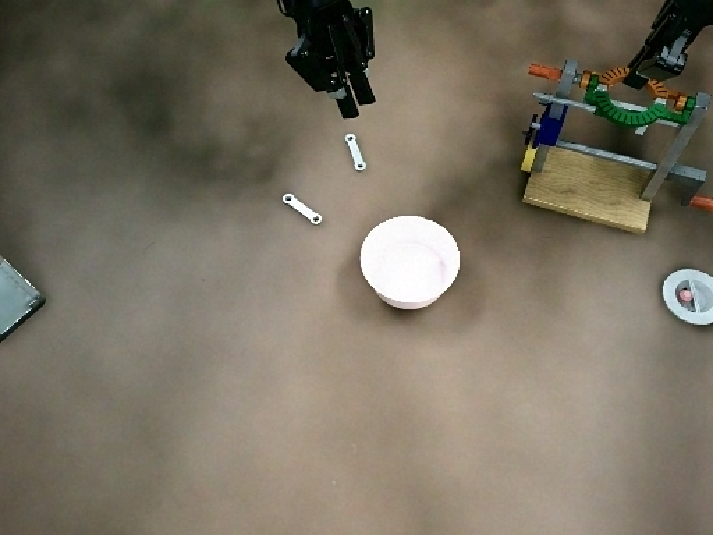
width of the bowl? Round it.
12 centimeters
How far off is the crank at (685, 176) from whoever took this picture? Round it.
79 centimeters
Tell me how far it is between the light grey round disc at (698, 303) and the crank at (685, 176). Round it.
16 centimeters
